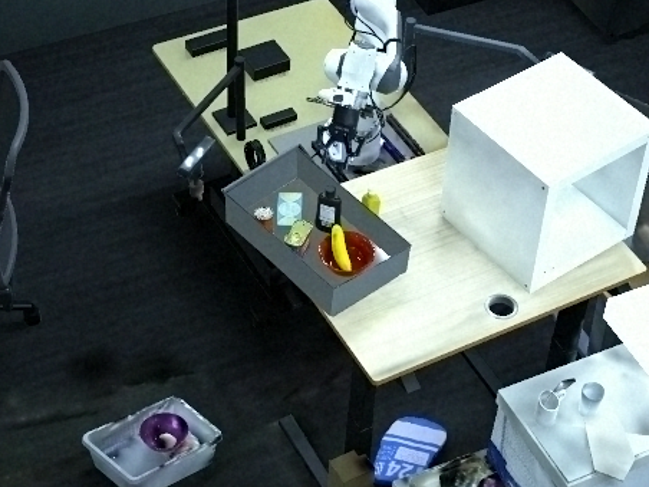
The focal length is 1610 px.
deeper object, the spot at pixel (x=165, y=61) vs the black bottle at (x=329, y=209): the spot at pixel (x=165, y=61)
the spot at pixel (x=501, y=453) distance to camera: 15ft
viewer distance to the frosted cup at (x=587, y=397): 14ft
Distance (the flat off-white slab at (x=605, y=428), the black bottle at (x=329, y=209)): 3ft
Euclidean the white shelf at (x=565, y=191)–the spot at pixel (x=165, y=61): 5ft
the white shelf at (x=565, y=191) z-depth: 16ft
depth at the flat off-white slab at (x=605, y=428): 14ft
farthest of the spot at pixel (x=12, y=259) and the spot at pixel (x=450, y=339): the spot at pixel (x=12, y=259)
